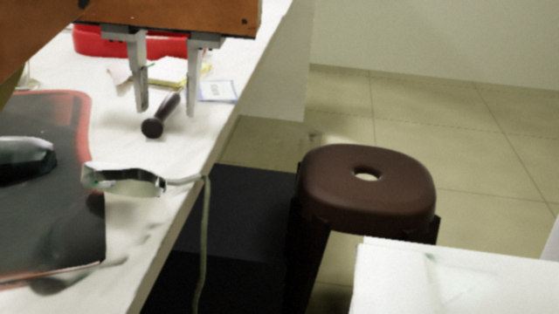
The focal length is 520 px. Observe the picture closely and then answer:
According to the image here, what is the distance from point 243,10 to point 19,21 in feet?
0.981

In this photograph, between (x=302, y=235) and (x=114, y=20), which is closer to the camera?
(x=114, y=20)

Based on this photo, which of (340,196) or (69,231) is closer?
(69,231)

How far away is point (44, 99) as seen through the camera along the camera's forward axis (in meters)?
0.493

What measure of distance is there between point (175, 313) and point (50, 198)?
86.4 centimetres

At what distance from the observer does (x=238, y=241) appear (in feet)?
3.644

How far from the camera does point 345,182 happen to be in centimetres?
102.3

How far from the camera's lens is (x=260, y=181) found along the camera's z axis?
4.378 feet

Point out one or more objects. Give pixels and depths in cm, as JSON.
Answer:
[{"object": "stool", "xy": [320, 207], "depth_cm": 97.9}, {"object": "black screwdriver", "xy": [162, 114], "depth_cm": 45.6}, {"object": "round disc", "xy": [105, 171], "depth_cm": 31.7}]

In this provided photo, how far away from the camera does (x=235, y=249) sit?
42.77 inches

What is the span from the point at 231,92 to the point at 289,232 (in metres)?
0.561

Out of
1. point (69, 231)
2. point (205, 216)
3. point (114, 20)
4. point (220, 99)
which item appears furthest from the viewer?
point (220, 99)

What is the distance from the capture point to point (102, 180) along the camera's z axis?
0.320 meters

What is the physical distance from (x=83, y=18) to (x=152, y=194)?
0.170m

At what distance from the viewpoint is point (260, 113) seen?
2360 millimetres

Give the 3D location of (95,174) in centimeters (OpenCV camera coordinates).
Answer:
(-11.2, 1.0, 31.9)

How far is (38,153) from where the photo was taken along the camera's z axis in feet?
1.228

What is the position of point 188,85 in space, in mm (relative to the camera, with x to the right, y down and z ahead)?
(-79, -61, 451)
